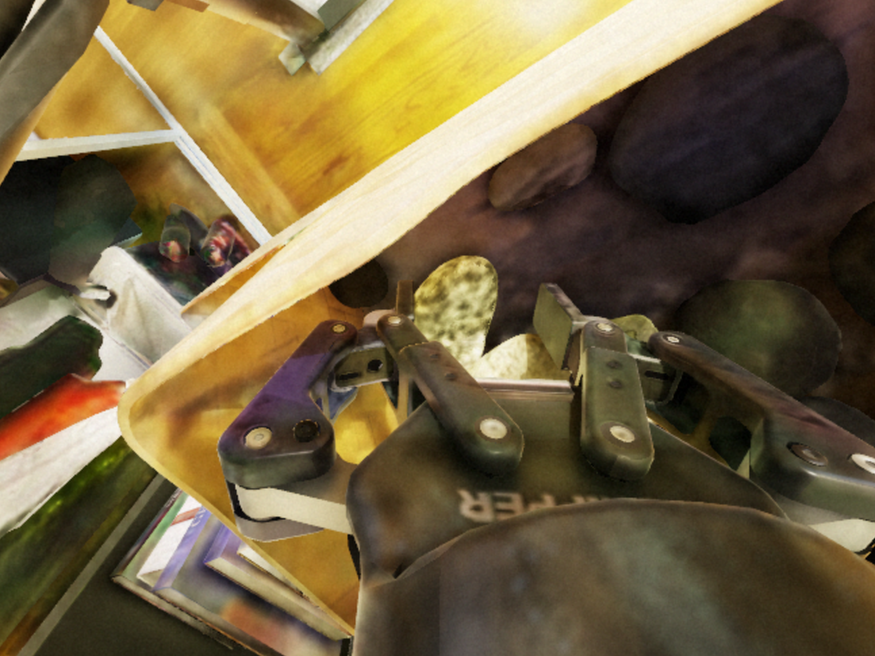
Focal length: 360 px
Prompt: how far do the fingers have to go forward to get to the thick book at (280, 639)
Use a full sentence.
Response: The forward distance from the fingertips along the tool axis to the thick book at (280, 639) is 0.8 centimetres.

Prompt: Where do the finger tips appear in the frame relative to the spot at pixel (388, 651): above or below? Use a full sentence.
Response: The finger tips appear above the spot at pixel (388, 651) in the frame.

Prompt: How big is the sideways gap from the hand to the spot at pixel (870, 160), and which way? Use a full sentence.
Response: Seen from the wrist camera, the spot at pixel (870, 160) is offset from the fingertips by 16.7 centimetres right.

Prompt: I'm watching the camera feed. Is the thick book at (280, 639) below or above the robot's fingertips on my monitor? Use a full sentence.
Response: In the picture, the thick book at (280, 639) is below the robot's fingertips.

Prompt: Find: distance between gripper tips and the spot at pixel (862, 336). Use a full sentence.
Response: From the fingertips, the distance to the spot at pixel (862, 336) comes to 21.3 centimetres.

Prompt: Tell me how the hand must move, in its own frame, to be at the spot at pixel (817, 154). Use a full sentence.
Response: To bring the fingertips to the spot at pixel (817, 154), the gripper must move 14.5 centimetres right, 6.2 centimetres up and 1.9 centimetres forward.

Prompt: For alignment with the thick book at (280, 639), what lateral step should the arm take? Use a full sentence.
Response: The side offset from the fingertips to the thick book at (280, 639) works out to 14.4 centimetres left.

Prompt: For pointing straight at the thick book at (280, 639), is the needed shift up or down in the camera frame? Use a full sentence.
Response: To aim directly at the thick book at (280, 639), the end effector must shift, in its own camera frame, down.

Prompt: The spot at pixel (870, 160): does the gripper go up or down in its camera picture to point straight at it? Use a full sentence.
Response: To point straight at the spot at pixel (870, 160), the robot's hand shifts in its camera picture up.

